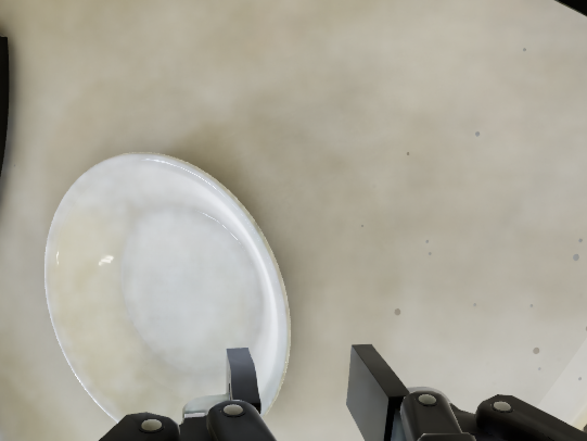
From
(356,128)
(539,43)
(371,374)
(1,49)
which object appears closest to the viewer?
(371,374)

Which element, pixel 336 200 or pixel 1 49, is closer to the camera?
pixel 336 200

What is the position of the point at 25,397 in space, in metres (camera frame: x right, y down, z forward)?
(-0.186, 0.122, 0.340)

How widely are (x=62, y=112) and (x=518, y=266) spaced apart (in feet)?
0.781

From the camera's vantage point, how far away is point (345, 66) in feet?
0.702

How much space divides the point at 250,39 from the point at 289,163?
56 millimetres

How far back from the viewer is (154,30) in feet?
0.815

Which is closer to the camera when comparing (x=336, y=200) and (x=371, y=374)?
(x=371, y=374)

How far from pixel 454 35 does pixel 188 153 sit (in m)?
0.128

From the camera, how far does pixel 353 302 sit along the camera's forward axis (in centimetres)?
22.7

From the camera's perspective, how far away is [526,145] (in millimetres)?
190

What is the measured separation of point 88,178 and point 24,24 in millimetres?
127

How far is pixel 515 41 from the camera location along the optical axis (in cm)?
18.5

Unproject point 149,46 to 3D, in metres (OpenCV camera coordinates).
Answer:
(-0.066, -0.085, 0.251)

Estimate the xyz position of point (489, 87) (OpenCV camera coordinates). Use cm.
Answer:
(7.2, -4.9, 19.2)

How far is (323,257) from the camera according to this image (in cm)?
23.0

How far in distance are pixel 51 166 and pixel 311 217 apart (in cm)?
15.9

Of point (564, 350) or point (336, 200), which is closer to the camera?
point (564, 350)

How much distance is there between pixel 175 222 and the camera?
256 millimetres

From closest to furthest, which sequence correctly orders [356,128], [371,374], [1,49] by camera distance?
[371,374]
[356,128]
[1,49]

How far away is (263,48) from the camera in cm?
22.7

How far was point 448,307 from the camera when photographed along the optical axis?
0.690ft

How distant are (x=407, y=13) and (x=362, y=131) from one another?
50 millimetres
